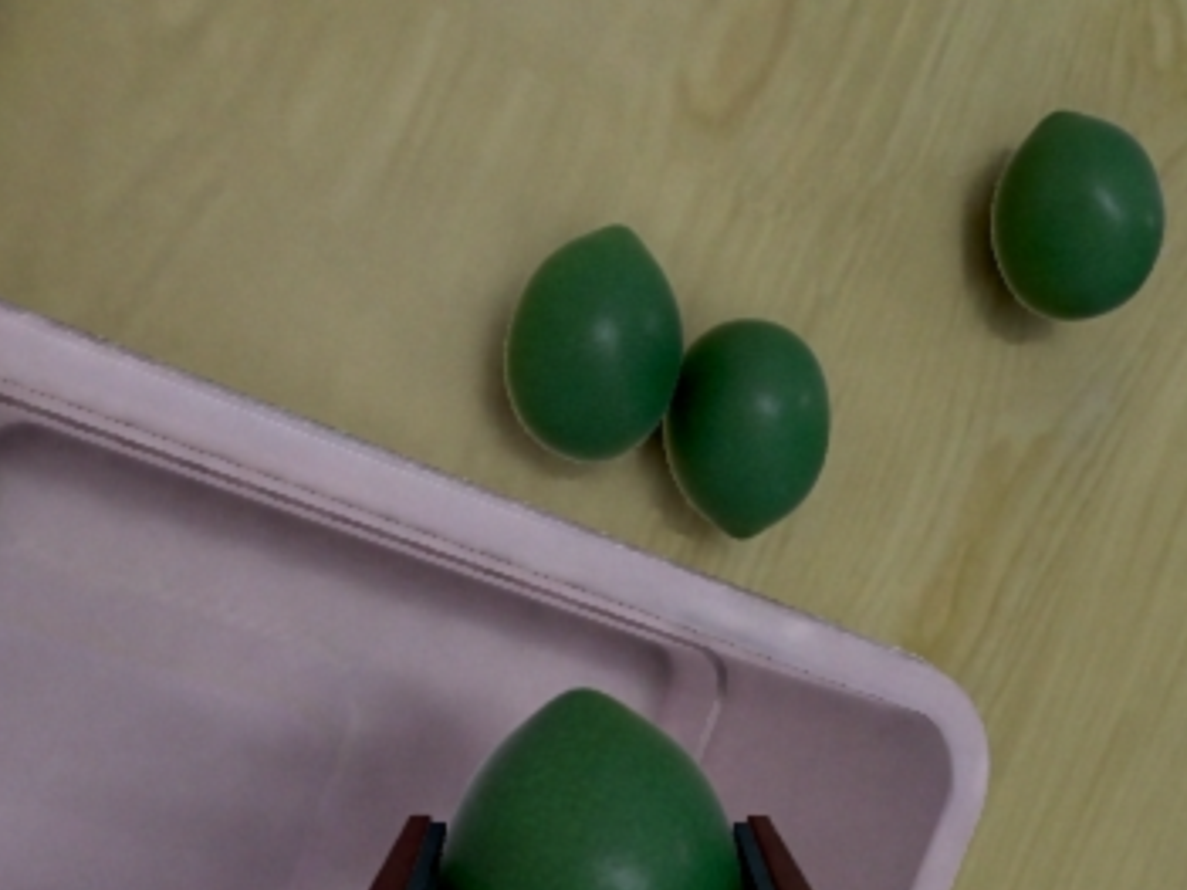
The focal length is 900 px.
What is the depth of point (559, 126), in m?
0.306
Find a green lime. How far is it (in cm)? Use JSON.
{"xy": [745, 482], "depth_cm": 28.9}
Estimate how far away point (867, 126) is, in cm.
33.9
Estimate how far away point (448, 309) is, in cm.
30.3
